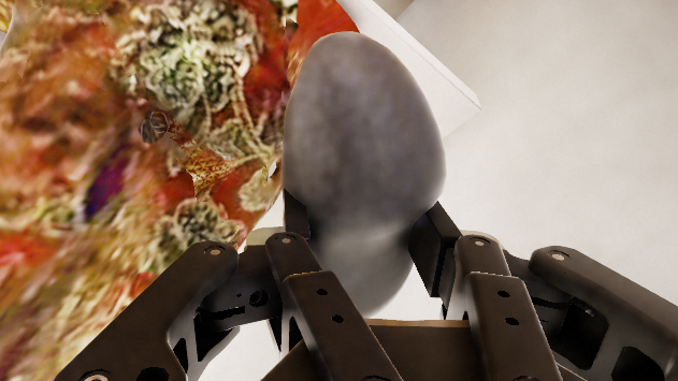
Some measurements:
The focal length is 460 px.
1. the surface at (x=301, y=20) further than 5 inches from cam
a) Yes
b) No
a
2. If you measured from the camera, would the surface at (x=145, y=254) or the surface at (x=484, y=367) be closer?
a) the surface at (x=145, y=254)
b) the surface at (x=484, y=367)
b
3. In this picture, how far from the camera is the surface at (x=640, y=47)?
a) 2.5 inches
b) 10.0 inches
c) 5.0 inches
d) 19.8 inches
b
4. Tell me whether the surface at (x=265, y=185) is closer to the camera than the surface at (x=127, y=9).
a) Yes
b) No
b
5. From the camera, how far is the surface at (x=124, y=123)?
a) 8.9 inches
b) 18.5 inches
a
